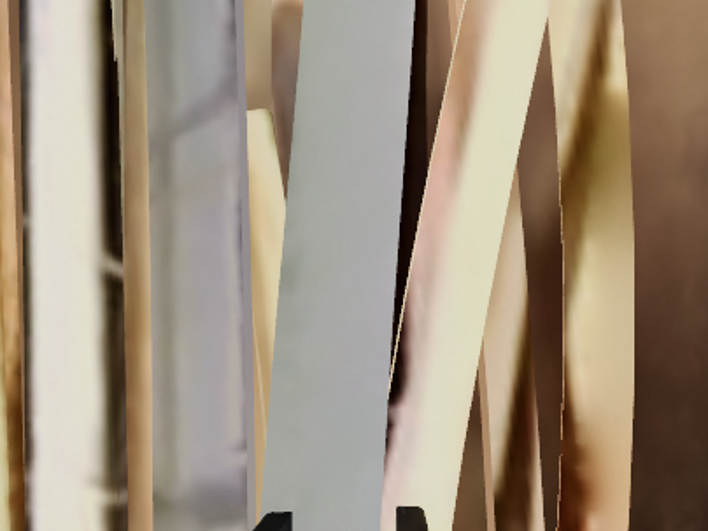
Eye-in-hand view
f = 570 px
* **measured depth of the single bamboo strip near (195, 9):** 178 mm.
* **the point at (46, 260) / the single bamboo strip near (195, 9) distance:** 86 mm.
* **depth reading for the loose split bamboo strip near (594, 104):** 166 mm.
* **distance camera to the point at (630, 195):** 164 mm.
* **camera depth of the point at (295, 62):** 185 mm.
